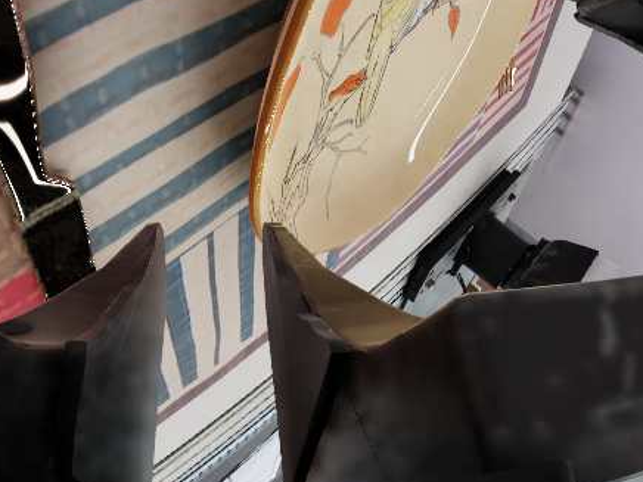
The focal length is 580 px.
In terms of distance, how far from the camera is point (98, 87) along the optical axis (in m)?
0.135

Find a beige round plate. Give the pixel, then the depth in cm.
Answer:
[419, 5], 21.7 cm

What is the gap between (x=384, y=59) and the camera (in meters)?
0.223

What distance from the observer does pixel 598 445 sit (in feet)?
0.106

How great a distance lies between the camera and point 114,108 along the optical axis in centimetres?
14.4

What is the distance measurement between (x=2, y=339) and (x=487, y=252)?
23.12 inches

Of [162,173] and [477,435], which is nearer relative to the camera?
[477,435]

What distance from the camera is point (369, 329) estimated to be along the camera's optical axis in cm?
7.6

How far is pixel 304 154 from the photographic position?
0.216 m

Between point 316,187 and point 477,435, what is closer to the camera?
point 477,435

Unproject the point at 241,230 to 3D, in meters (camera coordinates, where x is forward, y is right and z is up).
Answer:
(0.245, -0.034, 0.004)

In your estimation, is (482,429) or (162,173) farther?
(162,173)

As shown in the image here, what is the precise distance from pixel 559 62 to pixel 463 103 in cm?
34.9

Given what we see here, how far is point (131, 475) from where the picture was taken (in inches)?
3.59

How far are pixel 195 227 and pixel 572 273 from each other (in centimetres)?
44.2

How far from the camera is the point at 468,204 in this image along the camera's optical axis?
608 millimetres

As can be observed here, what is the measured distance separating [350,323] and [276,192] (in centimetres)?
12.8

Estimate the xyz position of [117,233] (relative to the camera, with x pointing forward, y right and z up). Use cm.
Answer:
(17.9, -6.6, 0.2)
